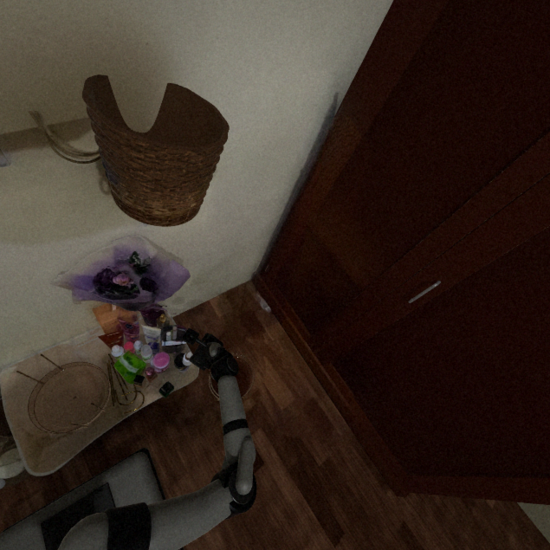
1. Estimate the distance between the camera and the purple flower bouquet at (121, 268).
About 913 millimetres.
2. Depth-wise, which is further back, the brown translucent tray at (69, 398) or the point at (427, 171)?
The brown translucent tray at (69, 398).
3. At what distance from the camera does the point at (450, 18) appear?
About 688 millimetres.
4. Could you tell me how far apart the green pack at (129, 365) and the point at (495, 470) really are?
About 1418 millimetres.
